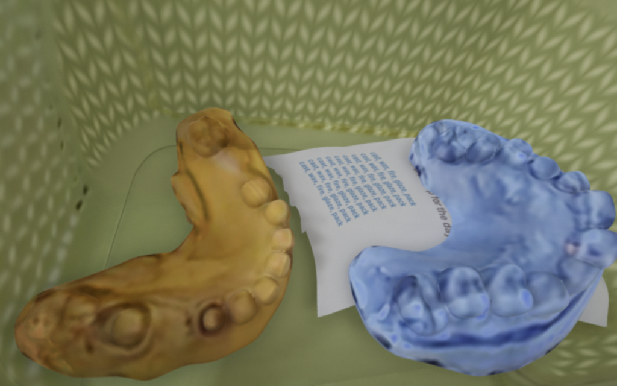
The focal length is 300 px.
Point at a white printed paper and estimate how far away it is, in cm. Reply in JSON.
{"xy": [381, 175], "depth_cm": 10.4}
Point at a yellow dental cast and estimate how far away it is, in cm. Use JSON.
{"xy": [133, 316], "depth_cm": 6.3}
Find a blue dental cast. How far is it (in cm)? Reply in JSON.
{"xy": [479, 303], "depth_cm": 5.7}
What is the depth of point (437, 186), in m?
0.097
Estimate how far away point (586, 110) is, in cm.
10.4
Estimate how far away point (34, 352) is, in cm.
6.1
